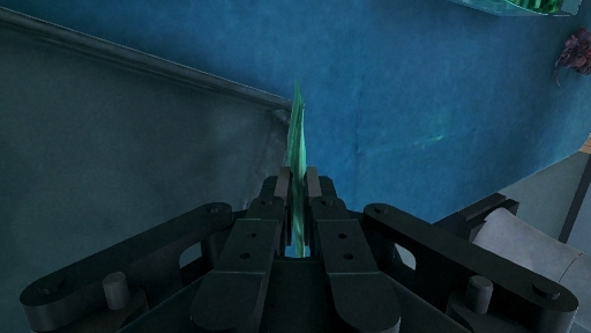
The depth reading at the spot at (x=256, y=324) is 61 mm.
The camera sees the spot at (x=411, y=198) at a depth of 487 mm.
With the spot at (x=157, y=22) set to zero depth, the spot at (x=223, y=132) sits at 54 mm.
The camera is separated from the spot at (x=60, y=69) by 211 mm.
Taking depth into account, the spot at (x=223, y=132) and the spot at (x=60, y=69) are 122 mm apart.
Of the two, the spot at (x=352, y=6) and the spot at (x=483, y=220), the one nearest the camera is the spot at (x=352, y=6).
